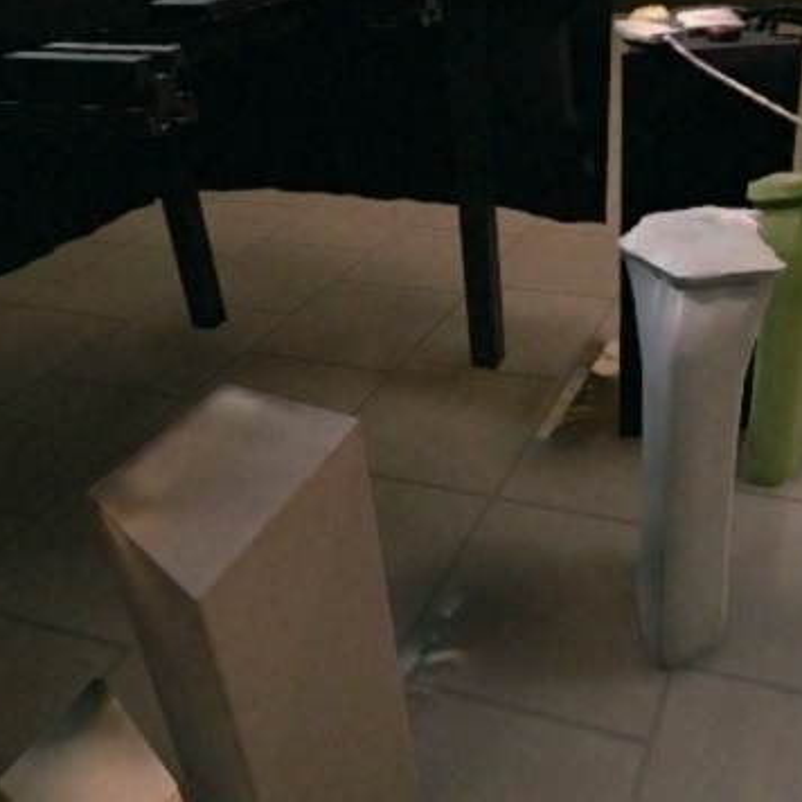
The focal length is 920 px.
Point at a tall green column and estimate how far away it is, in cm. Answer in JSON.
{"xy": [787, 417], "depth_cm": 128.4}
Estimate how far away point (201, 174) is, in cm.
178.6
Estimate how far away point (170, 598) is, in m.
0.558
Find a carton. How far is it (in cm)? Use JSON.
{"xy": [244, 625], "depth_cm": 57.0}
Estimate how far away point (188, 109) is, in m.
0.258
